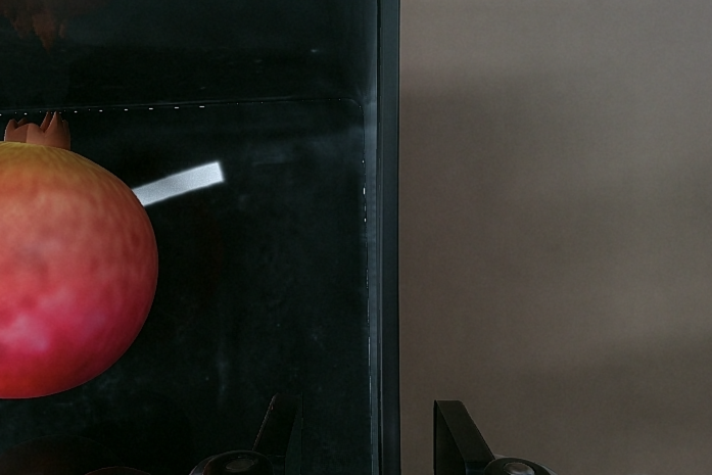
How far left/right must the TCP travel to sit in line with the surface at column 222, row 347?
Left 5.6 cm

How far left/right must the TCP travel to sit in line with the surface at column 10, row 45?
Left 10.0 cm

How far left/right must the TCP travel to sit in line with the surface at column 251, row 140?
Left 4.3 cm

